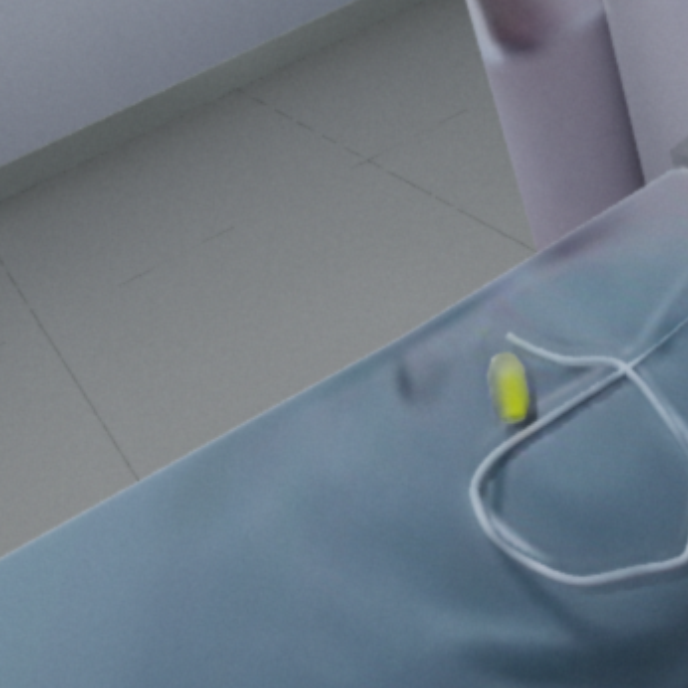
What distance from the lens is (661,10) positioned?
1.43m

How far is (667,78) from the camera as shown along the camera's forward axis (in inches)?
58.46

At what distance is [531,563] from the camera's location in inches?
30.16

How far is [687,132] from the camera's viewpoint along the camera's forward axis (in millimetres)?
1506

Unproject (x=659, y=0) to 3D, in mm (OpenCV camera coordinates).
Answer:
(350, -382, 1421)

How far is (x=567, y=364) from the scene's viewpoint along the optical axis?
2.743ft

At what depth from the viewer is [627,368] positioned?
0.82 m

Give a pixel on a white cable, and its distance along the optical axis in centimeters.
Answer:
[480, 474], 79.2 centimeters

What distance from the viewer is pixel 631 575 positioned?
77.3 cm

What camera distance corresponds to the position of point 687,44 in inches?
55.81
